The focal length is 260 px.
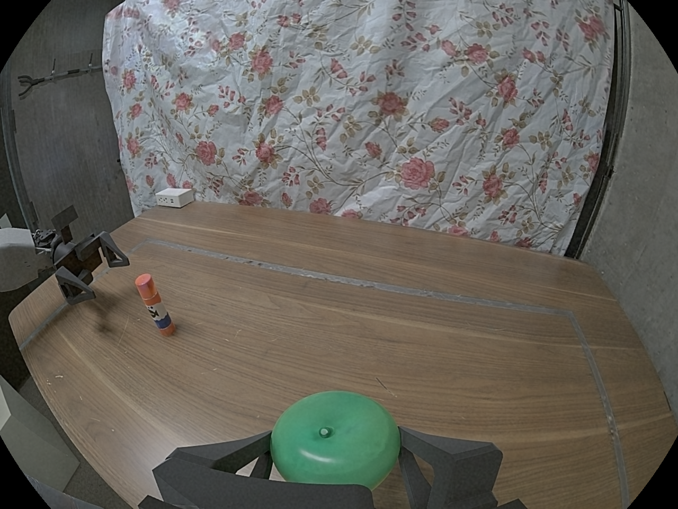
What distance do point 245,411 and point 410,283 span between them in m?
0.35

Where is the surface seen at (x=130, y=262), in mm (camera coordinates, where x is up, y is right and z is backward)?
(-19, -508, -504)

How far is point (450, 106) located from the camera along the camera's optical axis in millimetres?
497

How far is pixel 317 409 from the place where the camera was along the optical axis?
126mm

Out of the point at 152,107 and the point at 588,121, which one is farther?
the point at 152,107

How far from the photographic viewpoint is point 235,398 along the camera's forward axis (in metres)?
0.27

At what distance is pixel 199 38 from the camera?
0.48 meters

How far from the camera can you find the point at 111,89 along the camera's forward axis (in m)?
0.59

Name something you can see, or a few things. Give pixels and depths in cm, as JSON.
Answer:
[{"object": "green apple", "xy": [335, 430], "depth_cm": 11.4}, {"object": "orange cylinder", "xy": [149, 287], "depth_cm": 29.6}, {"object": "white power socket box", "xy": [171, 201], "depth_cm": 76.8}, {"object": "orange glue stick", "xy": [160, 313], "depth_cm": 32.1}]

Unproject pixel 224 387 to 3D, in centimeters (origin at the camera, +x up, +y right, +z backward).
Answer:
(-16.9, -14.5, -28.5)

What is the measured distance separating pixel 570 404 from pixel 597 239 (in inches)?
23.71

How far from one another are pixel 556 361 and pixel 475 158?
471 mm

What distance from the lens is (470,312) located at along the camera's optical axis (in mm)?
411

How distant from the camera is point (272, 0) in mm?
407

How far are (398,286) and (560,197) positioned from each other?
0.53 m

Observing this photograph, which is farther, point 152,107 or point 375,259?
point 152,107

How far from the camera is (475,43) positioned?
15.62 inches

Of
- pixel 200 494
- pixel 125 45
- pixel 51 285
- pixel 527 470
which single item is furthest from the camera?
pixel 125 45
